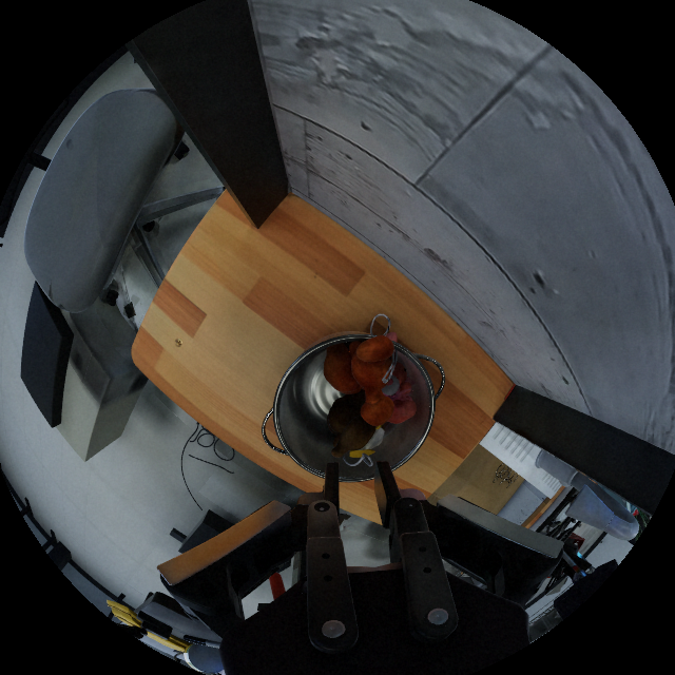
In three-dimensional space, how far apart are the orange plush toy at (346, 364) and pixel (114, 469)? In meters, please.

1.54 metres

which is nearer, pixel (378, 259) or pixel (170, 171)

pixel (378, 259)

How long would a straight line from pixel (437, 191) to pixel (343, 176) be? In meters, please.

0.07 metres

Find the distance between pixel (437, 191) and the camera. In meters, please.

0.09 metres

farther from camera: pixel (238, 124) or the orange plush toy at (346, 364)?

the orange plush toy at (346, 364)

Okay, pixel (244, 300) versus pixel (114, 469): which one's closer to the camera?

pixel (244, 300)

Let me know the depth of pixel (343, 176). In meters, please.

0.13 metres

